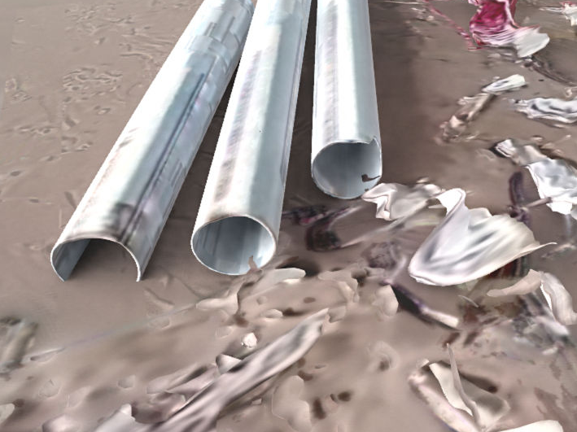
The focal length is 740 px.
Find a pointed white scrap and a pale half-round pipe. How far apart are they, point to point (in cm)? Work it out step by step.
Pointed white scrap: at (472, 234), depth ≈ 84.1 cm
Pale half-round pipe: at (147, 148), depth ≈ 90.8 cm
Difference in the image plane ≈ 40.3 cm
Depth difference = 90.8 − 84.1 = 6.7 cm
Distance = √(difference in the image plane² + depth difference²) = √(40.3² + 6.7²) = 40.9 cm
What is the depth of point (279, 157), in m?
0.888
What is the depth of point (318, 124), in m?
0.938
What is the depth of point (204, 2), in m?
1.254
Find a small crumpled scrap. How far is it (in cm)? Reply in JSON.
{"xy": [395, 201], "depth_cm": 91.2}
